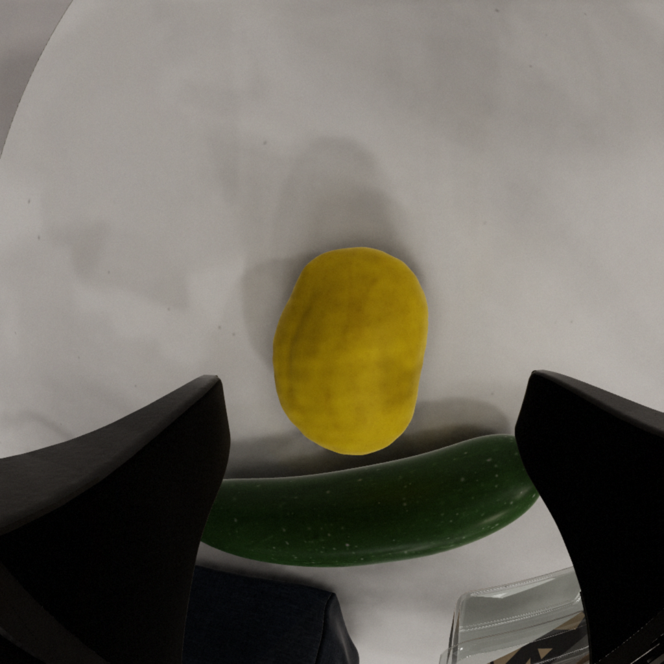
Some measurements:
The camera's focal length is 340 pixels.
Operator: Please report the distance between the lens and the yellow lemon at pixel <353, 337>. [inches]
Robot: 3.2 inches
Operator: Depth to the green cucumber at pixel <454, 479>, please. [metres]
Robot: 0.107 metres
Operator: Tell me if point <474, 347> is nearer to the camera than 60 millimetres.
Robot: no
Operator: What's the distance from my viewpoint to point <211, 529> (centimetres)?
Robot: 12.5 centimetres
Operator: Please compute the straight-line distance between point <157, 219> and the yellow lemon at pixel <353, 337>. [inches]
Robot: 4.0 inches
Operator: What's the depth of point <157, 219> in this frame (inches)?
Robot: 4.9 inches
